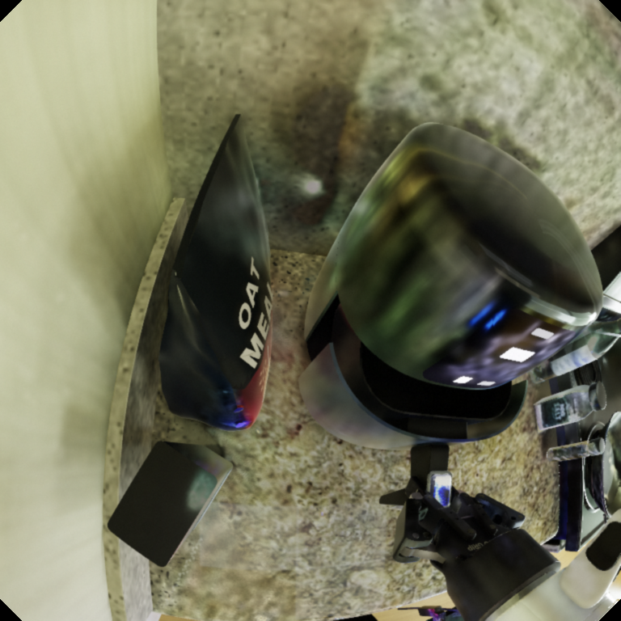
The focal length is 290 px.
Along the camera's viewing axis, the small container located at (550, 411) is 42.7 cm out.
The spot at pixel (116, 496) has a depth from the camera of 20.6 cm.
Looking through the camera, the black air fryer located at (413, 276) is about 18.9 cm away.
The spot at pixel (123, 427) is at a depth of 24.1 cm.
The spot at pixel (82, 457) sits 17.8 cm from the camera.
